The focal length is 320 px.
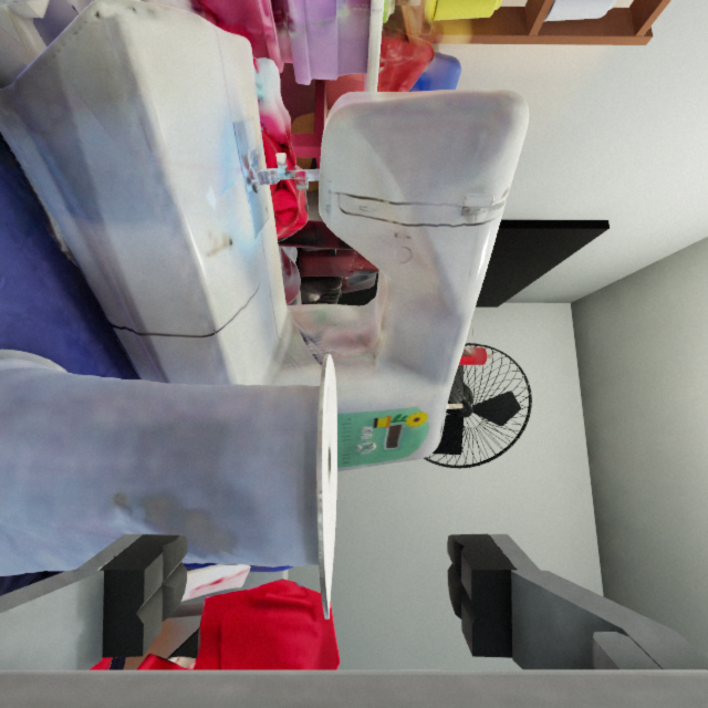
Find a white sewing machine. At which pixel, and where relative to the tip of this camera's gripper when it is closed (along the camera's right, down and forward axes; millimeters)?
(190,247), offset (-93, -121, 117)

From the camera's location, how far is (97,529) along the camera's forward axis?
0.126m

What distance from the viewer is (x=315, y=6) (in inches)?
12.03

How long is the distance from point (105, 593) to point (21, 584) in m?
0.568

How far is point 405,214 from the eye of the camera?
0.225 meters

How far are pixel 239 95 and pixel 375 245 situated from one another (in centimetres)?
14.9

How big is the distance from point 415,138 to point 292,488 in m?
0.213

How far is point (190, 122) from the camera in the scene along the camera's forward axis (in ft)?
0.601

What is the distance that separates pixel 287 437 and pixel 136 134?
6.64 inches

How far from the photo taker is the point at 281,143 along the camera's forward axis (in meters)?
0.379

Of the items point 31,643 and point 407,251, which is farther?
point 407,251

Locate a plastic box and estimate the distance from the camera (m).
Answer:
(279,16), 0.319 m

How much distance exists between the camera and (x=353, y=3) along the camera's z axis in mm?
308

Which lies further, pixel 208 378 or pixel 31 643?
pixel 208 378

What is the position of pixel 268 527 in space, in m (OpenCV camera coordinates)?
(-0.034, 0.068, 0.126)

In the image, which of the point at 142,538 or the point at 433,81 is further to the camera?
the point at 433,81

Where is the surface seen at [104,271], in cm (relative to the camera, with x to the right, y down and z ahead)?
(-16.7, -5.5, 21.5)

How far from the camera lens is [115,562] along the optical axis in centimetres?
6.9

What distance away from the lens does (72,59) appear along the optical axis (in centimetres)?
14.3
